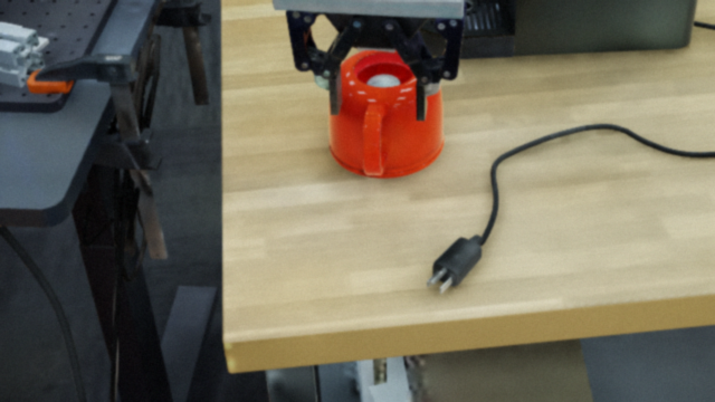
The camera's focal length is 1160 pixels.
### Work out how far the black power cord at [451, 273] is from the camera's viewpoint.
926 mm.

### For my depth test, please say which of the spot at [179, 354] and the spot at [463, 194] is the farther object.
The spot at [179, 354].

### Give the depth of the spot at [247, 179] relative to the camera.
1055 mm.

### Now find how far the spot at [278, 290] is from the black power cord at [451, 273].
142 mm.

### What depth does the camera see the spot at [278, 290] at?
943 mm.

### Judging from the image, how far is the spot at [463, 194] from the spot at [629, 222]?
146 mm.

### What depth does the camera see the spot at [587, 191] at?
1020 mm.

